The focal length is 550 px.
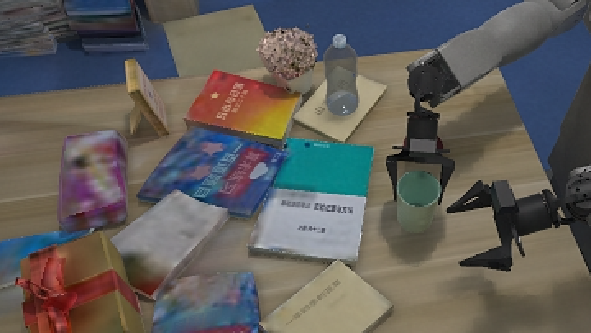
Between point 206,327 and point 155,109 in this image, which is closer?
point 206,327

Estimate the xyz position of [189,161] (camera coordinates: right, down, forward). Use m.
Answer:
(-0.210, -0.014, 1.203)

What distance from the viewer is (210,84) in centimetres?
132.5

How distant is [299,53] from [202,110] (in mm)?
257

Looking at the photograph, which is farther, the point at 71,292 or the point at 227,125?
the point at 227,125

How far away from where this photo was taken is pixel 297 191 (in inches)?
45.23

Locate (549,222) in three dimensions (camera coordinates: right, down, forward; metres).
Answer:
(0.384, 0.087, 0.787)

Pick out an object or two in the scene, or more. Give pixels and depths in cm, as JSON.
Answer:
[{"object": "blue workbook", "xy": [217, 169], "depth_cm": 118.2}, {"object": "pale green cup", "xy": [412, 217], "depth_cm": 98.6}, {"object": "teal white book", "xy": [309, 168], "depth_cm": 117.9}, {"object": "gift box", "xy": [64, 317], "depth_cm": 93.6}, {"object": "whitish rectangular slab", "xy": [143, 250], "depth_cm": 109.7}]

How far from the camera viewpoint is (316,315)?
1.002 m

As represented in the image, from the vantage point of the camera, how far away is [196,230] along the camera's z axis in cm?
111.8

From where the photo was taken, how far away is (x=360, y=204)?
111.6cm

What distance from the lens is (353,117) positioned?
1248mm

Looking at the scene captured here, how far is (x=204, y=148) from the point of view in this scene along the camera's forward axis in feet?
3.998

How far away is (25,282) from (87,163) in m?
0.328

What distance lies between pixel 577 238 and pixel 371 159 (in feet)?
2.130

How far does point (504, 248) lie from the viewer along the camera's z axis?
2.578ft

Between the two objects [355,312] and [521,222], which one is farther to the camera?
[355,312]

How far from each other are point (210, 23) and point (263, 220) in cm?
100.1
